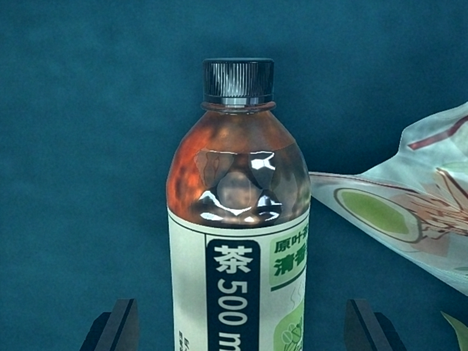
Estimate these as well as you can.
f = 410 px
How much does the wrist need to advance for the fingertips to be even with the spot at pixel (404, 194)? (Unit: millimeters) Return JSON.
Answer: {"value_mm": 15}
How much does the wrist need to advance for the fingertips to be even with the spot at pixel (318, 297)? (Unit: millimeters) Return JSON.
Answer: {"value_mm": 64}
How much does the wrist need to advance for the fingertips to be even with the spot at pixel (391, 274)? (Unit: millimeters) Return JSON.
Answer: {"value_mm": 64}
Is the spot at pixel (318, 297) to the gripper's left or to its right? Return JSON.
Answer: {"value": "right"}
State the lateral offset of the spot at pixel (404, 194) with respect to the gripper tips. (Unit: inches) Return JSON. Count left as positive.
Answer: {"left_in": -2.7}
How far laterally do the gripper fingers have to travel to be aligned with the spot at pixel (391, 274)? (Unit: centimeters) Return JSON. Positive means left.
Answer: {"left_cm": -9.0}
